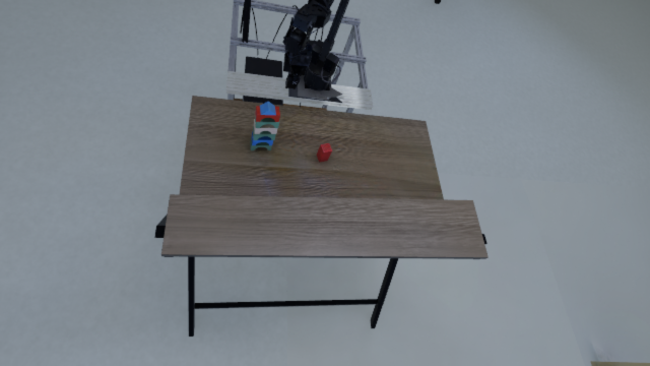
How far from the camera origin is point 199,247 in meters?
0.788

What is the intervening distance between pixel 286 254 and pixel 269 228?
0.074 metres

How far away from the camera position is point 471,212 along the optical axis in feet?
3.315

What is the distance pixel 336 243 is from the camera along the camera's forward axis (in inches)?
34.26

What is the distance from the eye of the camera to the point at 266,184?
1.045 m

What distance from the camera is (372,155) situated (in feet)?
3.891

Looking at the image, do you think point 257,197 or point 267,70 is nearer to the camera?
point 257,197

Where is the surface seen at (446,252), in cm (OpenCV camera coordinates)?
(31.2, 17.9, 93.3)

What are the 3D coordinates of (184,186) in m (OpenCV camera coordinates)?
(-0.380, 0.010, 0.982)

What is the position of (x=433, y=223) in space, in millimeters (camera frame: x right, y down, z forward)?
(287, 106, 964)

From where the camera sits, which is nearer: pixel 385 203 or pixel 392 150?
pixel 385 203

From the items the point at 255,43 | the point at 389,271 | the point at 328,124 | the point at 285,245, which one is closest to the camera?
the point at 285,245

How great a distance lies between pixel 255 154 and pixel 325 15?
1.467ft

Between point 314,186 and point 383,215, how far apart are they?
0.795 feet

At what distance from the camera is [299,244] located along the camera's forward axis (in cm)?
84.6

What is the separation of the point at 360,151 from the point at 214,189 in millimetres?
469

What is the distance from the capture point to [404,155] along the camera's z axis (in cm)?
122.0

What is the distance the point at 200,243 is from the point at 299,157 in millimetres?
430

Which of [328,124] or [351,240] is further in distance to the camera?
[328,124]

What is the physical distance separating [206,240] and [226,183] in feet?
0.824

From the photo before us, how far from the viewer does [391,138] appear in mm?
1238

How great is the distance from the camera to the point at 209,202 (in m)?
0.839

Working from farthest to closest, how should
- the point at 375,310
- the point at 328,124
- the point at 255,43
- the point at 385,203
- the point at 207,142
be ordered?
the point at 375,310 → the point at 255,43 → the point at 328,124 → the point at 207,142 → the point at 385,203
